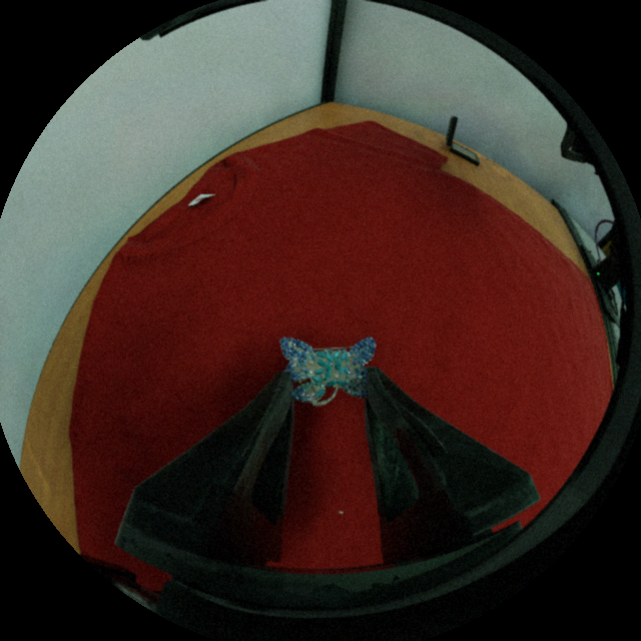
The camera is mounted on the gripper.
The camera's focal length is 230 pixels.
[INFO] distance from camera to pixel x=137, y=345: 12.5 cm
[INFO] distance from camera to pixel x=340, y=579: 1.6 cm
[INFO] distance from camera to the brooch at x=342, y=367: 9.2 cm
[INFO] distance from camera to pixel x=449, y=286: 16.5 cm
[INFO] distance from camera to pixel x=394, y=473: 6.9 cm
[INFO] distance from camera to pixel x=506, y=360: 14.0 cm
